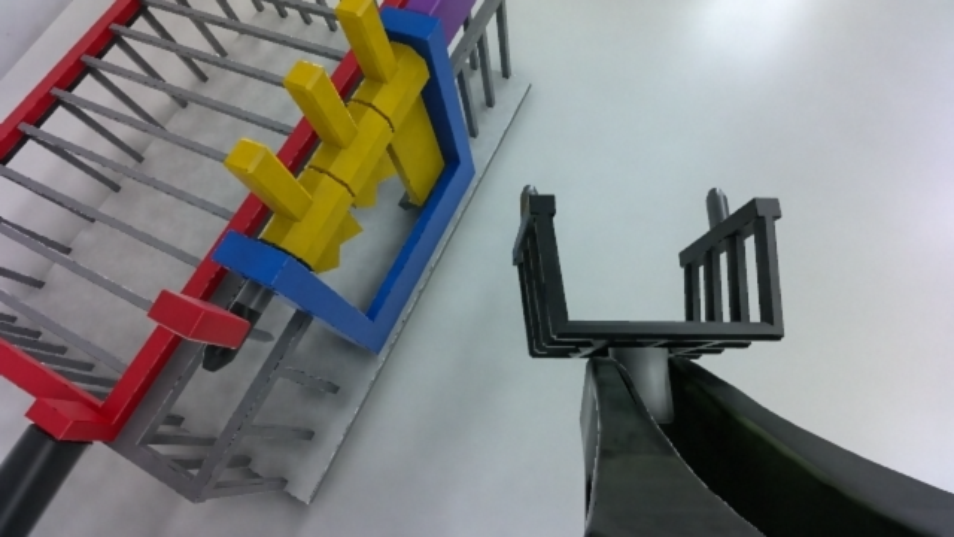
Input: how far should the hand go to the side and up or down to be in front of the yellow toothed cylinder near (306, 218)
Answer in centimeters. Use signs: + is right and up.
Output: (-9.0, +3.6)
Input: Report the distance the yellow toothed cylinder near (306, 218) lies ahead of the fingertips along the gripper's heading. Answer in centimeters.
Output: 3.5
